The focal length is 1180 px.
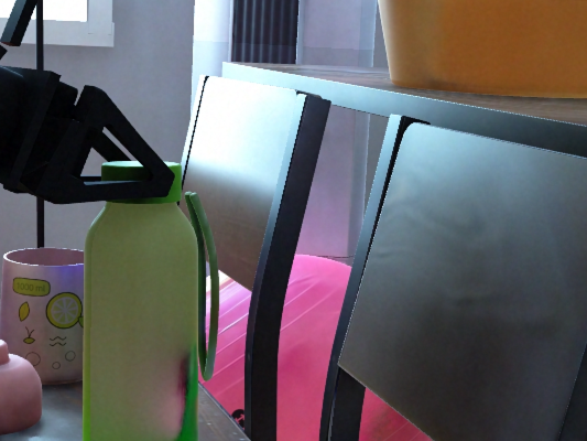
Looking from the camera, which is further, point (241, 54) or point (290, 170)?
point (241, 54)

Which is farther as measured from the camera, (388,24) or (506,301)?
(388,24)

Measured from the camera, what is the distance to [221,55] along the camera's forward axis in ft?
6.977

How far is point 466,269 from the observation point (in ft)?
2.502

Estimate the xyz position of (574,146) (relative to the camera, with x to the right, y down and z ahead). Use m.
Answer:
(0.173, -0.046, 0.727)

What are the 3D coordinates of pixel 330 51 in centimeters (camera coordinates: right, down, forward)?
(6.5, -29.4, 204.9)

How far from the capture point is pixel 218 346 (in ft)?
5.540

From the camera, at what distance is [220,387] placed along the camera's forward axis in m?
1.664

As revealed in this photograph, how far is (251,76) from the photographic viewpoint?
1410 millimetres

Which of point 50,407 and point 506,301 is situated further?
point 50,407

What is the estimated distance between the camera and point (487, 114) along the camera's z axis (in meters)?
0.836

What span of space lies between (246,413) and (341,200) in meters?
0.999

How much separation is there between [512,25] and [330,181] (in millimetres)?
1102

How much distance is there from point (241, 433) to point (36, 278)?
276 mm

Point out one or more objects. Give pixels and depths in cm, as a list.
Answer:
- pink lid (2,404): 107.9 cm
- black metal stand (40,20): 220.2 cm
- green bottle (152,310): 68.7 cm

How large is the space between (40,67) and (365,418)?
38.61 inches

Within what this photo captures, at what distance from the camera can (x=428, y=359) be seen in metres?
0.781

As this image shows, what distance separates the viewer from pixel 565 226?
671mm
